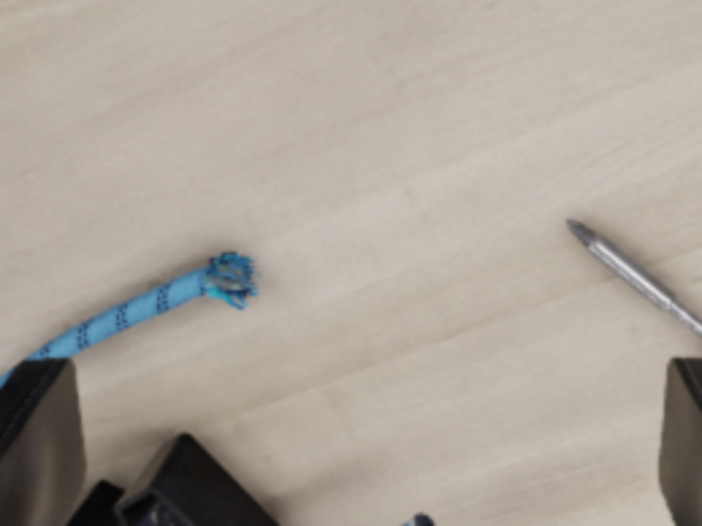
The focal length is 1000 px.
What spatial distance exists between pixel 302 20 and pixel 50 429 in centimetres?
31.2

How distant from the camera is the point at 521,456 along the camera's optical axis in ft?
1.70

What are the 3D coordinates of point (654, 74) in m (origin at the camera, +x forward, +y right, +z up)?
(0.412, 0.128, 0.079)

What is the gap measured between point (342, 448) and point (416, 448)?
0.128 ft

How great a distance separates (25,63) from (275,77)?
0.364 feet

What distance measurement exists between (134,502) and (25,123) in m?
0.19

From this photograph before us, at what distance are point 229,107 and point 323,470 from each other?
0.21 meters

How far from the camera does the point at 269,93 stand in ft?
1.45

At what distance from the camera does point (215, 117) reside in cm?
44.9

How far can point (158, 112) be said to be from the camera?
0.45m

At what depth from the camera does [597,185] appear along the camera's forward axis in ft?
1.44

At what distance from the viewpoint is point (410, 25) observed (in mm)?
417

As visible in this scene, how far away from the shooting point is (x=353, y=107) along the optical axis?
43.8cm

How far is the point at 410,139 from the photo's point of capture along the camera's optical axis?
1.448 feet

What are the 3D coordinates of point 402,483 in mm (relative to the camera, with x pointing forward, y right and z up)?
(536, 28, -119)

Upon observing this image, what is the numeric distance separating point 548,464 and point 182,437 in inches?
7.58

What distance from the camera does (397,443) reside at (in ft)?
1.72

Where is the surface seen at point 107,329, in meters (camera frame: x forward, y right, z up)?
(0.497, -0.119, -0.033)
